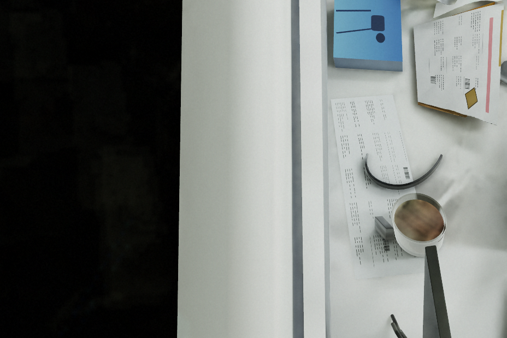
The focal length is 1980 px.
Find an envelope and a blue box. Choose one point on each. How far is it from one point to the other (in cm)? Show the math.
Envelope: pixel (442, 63), depth ≈ 374.6 cm
Blue box: pixel (357, 20), depth ≈ 376.9 cm
Gap in the image plane ≈ 17.9 cm
Depth gap = 376.9 - 374.6 = 2.3 cm
Straight-line distance = √(gap in the image plane² + depth gap²) = √(17.9² + 2.3²) = 18.0 cm
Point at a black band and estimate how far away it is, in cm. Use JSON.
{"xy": [427, 174], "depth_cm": 367.7}
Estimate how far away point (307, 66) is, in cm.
320.3
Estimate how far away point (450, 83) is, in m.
3.723
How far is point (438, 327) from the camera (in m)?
3.088
